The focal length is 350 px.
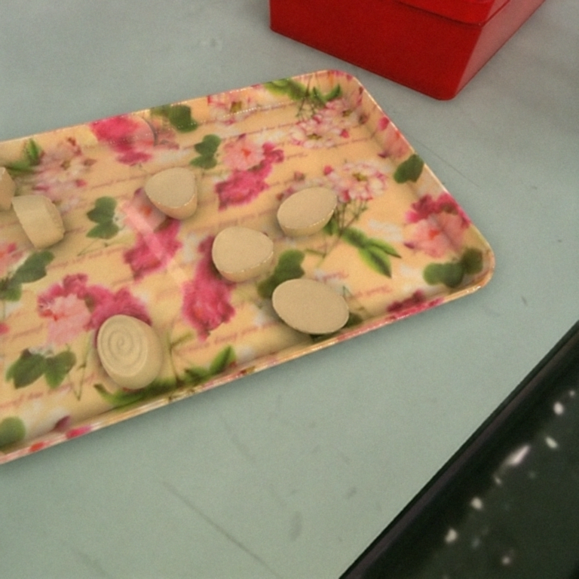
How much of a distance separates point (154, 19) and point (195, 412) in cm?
39.7

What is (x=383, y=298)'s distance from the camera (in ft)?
0.64

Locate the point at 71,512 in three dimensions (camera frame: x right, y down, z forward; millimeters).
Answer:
(-95, 97, 151)

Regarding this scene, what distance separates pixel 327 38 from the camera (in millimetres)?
312

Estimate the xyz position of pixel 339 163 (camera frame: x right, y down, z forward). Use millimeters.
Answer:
(36, -89, 246)

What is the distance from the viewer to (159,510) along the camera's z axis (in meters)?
0.15

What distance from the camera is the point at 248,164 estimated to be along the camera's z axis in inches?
9.71

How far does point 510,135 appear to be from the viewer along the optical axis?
267 mm

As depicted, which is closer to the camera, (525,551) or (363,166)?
(525,551)

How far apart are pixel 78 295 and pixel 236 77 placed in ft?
0.76

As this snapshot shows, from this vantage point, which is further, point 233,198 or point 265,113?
point 265,113

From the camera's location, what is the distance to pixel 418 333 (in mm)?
190

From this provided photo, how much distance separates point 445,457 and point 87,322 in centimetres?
19.4

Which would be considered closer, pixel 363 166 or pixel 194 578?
pixel 194 578

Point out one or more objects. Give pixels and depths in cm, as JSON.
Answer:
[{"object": "white chocolate", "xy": [133, 344], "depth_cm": 16.8}, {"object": "red box", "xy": [432, 59], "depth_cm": 26.9}]

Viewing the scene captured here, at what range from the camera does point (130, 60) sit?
0.32 meters

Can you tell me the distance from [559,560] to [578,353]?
9.6 centimetres

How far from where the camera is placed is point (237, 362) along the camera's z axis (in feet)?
0.58
